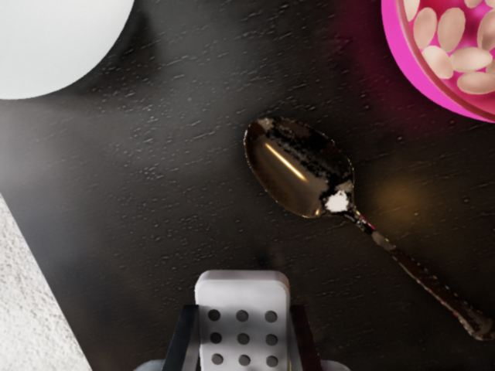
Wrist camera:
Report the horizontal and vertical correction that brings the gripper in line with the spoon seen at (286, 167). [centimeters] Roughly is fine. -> 2 cm right, then 6 cm up
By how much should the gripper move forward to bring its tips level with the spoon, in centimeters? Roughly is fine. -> 4 cm
